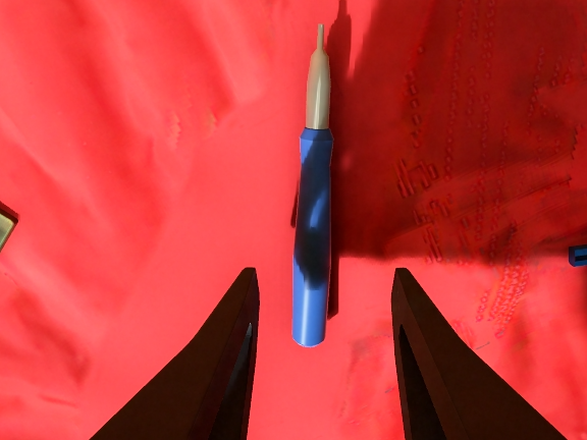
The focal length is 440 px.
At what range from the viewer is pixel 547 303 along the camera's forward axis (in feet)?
0.476

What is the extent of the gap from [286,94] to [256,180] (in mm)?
28

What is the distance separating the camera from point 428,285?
14.4cm

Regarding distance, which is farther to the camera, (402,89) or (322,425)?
(322,425)

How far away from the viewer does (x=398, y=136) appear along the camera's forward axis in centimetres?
13.3

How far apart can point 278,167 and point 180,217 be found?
0.114 feet

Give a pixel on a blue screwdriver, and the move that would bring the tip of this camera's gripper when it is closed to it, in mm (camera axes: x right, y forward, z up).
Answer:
(317, 292), offset (-1, 15, -6)

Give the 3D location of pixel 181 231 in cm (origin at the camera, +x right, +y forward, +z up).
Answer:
(-3.5, 14.2, -0.4)

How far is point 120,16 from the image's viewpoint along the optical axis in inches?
5.01

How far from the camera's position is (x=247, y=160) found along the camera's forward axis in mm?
137

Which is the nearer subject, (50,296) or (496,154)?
(496,154)

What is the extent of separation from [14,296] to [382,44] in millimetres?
143

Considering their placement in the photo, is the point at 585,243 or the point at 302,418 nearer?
the point at 585,243

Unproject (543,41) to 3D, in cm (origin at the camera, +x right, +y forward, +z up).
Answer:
(7.2, 12.3, 5.2)

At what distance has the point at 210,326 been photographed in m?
0.094

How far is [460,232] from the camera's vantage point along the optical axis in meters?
0.137

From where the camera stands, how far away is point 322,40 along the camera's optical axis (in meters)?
0.117

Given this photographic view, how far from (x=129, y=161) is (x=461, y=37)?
10.4cm
